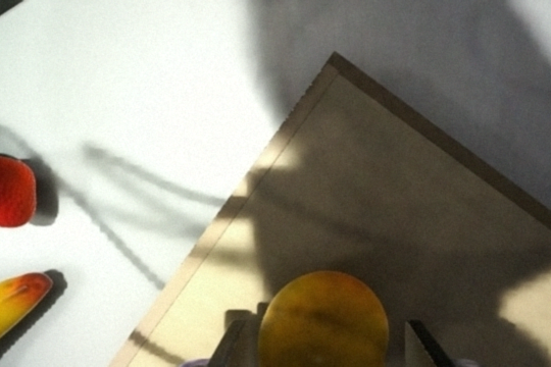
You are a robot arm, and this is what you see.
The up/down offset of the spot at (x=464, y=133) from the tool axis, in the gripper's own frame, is 10.4 centimeters up.
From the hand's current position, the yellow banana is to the left.
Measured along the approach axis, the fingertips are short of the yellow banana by 4.7 centimeters.
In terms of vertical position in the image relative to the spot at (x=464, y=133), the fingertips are further down.
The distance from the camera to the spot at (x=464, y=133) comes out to 21.8 centimeters.
